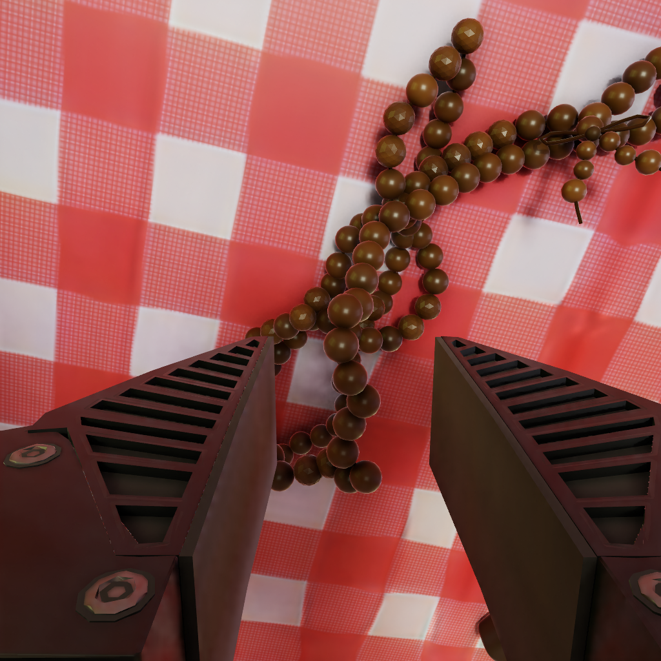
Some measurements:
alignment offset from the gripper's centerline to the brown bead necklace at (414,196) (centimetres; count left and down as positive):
[-1.7, -3.9]
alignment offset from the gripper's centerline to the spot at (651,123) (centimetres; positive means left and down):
[-8.3, -5.8]
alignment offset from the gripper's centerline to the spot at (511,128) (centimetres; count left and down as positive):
[-4.4, -5.7]
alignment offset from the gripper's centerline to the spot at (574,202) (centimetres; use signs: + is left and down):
[-5.6, -3.8]
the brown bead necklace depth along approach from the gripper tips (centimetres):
4.3
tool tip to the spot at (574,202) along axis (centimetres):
4.0
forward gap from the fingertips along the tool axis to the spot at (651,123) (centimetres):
5.8
